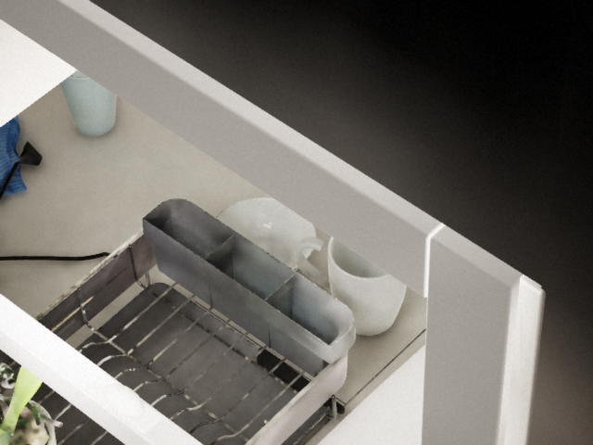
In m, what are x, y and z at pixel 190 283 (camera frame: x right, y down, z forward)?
(-0.131, 0.075, 2.488)

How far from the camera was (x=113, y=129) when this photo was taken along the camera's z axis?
2.773 m

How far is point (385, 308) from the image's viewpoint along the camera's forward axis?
2469mm

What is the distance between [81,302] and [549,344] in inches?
58.53

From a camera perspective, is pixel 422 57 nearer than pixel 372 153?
Yes

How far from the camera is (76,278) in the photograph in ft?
8.525

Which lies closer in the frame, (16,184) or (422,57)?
(422,57)

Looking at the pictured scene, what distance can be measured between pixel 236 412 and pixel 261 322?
0.118 metres

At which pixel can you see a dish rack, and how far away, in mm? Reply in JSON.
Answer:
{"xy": [102, 295], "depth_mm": 2482}

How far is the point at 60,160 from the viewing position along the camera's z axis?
273.6 cm

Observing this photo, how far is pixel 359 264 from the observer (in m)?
2.537

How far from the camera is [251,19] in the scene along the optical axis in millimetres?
1026

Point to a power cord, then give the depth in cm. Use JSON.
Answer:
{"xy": [14, 257], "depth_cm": 258.2}

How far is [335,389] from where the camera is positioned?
2.404 meters

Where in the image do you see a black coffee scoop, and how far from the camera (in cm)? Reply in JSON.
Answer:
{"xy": [33, 158], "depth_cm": 271.6}

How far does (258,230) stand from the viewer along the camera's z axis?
263.4cm

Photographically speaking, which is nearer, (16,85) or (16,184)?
(16,85)

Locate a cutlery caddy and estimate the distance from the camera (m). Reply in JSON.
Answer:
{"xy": [296, 306], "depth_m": 2.422}

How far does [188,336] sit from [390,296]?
0.263 m

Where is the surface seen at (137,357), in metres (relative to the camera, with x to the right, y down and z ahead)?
(-0.197, 0.167, 2.499)

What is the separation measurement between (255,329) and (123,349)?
163 millimetres
